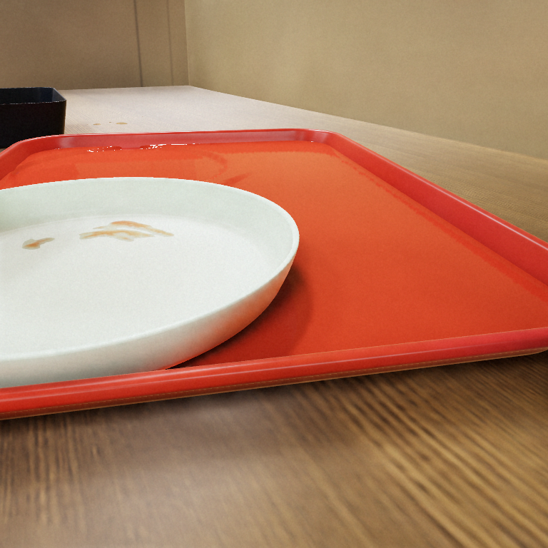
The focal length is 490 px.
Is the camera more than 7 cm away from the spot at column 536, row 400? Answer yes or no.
Yes
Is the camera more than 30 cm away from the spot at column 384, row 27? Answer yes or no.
Yes
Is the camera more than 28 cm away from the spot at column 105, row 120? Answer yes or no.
Yes
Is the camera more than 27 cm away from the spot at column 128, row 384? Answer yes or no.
No
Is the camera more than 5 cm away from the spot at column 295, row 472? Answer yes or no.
Yes
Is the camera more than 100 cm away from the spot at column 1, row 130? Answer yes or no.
No
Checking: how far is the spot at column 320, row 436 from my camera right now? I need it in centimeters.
13.7
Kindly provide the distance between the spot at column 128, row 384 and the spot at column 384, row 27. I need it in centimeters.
61.8
